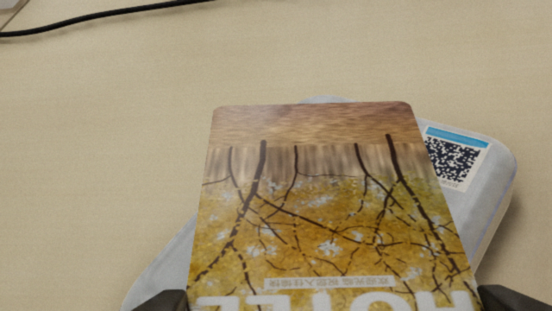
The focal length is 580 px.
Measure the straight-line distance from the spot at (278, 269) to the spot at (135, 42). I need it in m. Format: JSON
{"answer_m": 0.274}

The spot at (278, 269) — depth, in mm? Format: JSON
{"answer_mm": 111}

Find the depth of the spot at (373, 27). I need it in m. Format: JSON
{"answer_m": 0.321}

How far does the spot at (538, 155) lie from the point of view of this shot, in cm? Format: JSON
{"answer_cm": 22.6}

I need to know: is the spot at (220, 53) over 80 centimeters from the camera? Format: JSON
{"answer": false}

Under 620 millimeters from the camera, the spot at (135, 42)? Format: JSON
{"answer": true}

